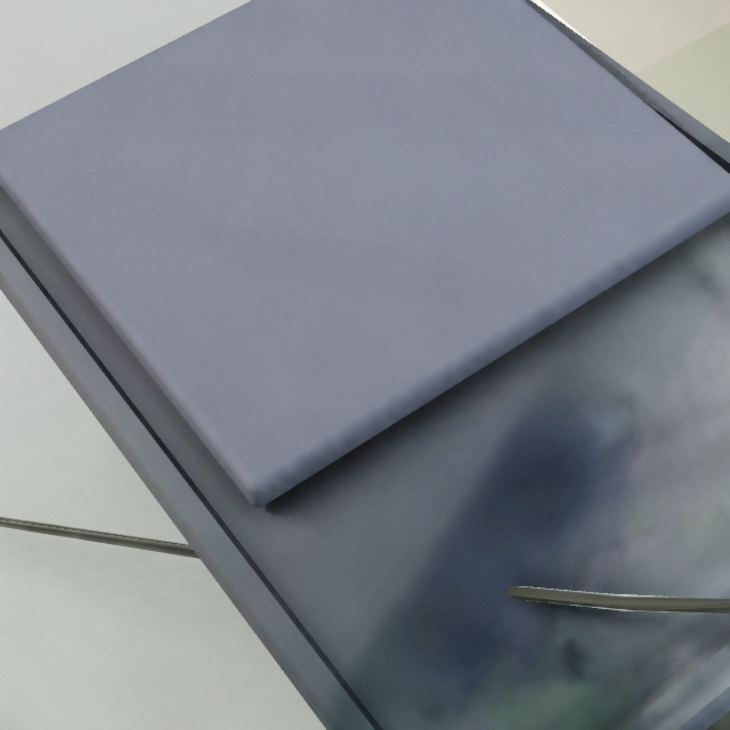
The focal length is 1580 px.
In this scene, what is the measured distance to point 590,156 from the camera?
708 millimetres

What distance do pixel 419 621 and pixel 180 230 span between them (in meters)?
0.209

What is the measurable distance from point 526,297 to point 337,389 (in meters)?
0.091

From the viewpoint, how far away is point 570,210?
2.264 ft

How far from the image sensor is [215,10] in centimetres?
109.6

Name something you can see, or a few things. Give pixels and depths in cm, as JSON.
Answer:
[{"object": "flat rectangular slab", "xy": [489, 145], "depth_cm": 71.5}]

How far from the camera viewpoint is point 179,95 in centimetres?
74.6

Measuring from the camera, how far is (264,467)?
623 mm

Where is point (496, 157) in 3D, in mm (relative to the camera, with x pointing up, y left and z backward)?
(93, -59, -711)

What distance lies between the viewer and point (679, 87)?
2105 mm

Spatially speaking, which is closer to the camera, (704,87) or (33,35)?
(33,35)

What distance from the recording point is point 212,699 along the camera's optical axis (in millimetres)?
798

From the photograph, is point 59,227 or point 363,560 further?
point 59,227

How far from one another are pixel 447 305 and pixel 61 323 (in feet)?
0.561

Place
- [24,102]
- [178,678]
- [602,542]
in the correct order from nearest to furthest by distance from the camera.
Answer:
[602,542] → [178,678] → [24,102]

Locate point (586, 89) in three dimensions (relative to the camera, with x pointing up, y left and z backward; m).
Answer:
(0.128, -0.103, -0.732)

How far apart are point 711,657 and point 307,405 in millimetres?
185

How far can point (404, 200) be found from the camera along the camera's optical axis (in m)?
0.699
